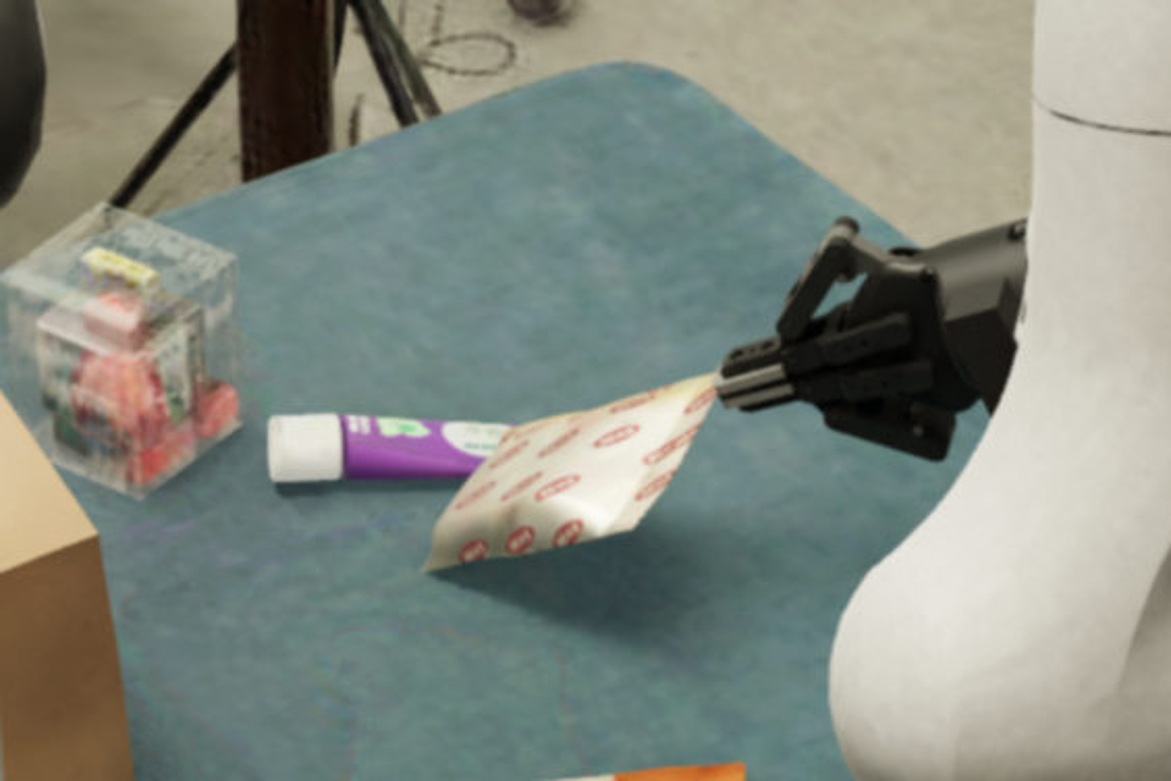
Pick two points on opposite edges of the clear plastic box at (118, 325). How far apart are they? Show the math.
Real size ≈ 13.0 cm
Edges: (54, 234), (207, 449)
Size in the image = √((207 − 54)² + (449 − 234)²) = 264 px
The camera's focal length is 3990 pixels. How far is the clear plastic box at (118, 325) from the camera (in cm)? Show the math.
Depth = focal length × real size ÷ size in the image = 3990 × 13.0 ÷ 264 = 196.5 cm
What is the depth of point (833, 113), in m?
3.77
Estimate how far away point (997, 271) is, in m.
1.76
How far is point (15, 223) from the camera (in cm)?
354.6
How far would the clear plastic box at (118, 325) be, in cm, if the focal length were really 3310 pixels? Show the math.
Depth = focal length × real size ÷ size in the image = 3310 × 13.0 ÷ 264 = 163.0 cm
